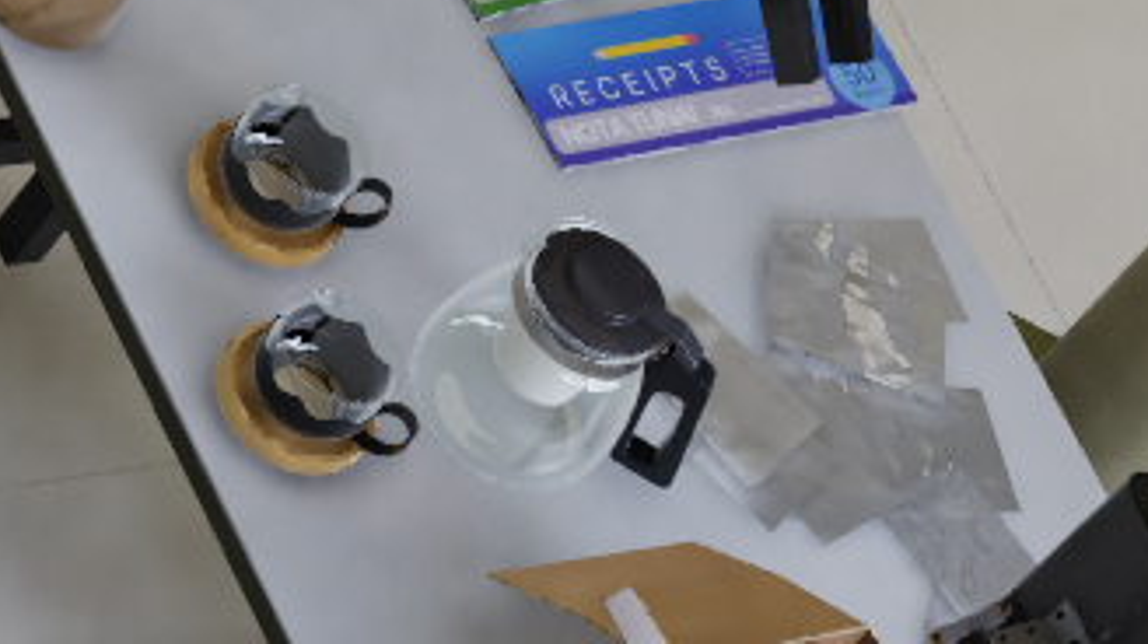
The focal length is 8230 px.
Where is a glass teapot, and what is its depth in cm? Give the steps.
Position in the image: (572, 390)
Endpoints: (483, 274), (664, 489)
Size in pixels = sqrt((664 - 483)**2 + (489 - 274)**2) = 281 px
Physical size ~ 16.1 cm
Distance = focal length * physical size / size in pixels = 8230 * 16.1 / 281 = 471.5 cm
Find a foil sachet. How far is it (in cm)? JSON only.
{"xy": [974, 565], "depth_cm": 463.2}
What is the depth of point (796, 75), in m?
4.47
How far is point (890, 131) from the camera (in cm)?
482.2
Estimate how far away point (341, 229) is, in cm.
450.0
